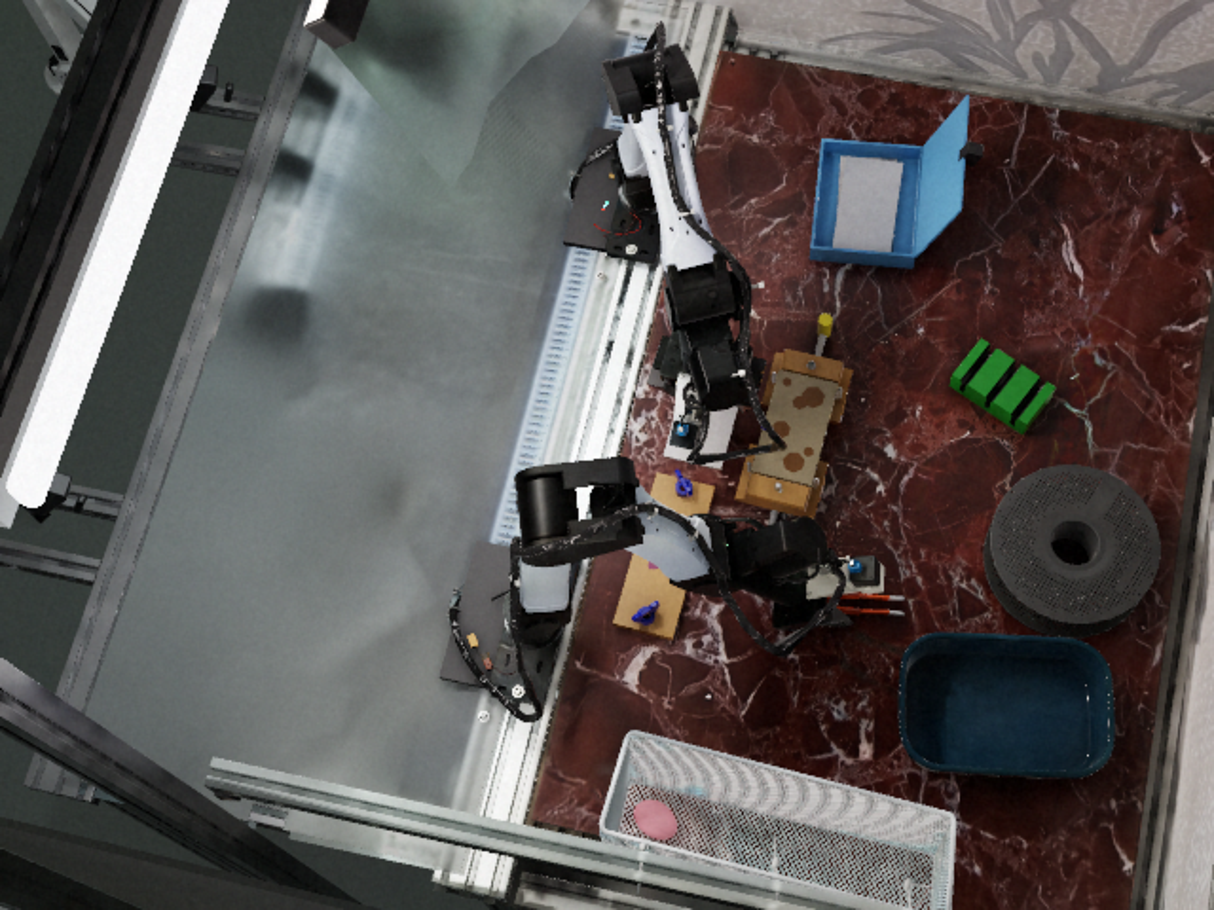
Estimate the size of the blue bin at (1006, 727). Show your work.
True size ≈ 24.6 cm
Edge pixels: (899, 700), (1113, 710)
Size in the image = √((1113 - 899)² + (710 - 700)²) = 214 px
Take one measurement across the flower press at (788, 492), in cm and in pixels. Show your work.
True size ≈ 10.2 cm
Edge pixels: (738, 488), (820, 495)
Size in the image = √((820 - 738)² + (495 - 488)²) = 82 px
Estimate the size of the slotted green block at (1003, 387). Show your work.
True size ≈ 11.6 cm
Edge pixels: (963, 360), (1041, 412)
Size in the image = √((1041 - 963)² + (412 - 360)²) = 94 px
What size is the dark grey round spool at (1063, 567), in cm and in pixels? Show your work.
True size ≈ 20.9 cm
Edge pixels: (1032, 629), (1110, 474)
Size in the image = √((1110 - 1032)² + (629 - 474)²) = 174 px
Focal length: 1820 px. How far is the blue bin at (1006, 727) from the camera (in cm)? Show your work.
Distance = focal length · true size / size in the image = 1820 · 24.6 / 214 = 209.2 cm
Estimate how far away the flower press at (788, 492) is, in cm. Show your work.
Distance = focal length · true size / size in the image = 1820 · 10.2 / 82 = 226.4 cm
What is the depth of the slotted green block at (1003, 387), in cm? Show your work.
Distance = focal length · true size / size in the image = 1820 · 11.6 / 94 = 224.6 cm
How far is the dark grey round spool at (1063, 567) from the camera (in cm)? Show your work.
Distance = focal length · true size / size in the image = 1820 · 20.9 / 174 = 218.6 cm
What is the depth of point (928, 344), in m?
2.34
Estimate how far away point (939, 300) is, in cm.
236.4
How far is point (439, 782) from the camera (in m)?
2.17
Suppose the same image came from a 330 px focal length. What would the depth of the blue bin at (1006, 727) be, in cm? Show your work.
Distance = focal length · true size / size in the image = 330 · 24.6 / 214 = 37.9 cm
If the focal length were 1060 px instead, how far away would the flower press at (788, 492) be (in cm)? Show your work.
Distance = focal length · true size / size in the image = 1060 · 10.2 / 82 = 131.9 cm
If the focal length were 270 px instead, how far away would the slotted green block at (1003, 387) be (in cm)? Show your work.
Distance = focal length · true size / size in the image = 270 · 11.6 / 94 = 33.3 cm
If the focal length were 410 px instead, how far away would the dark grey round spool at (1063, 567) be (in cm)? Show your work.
Distance = focal length · true size / size in the image = 410 · 20.9 / 174 = 49.2 cm
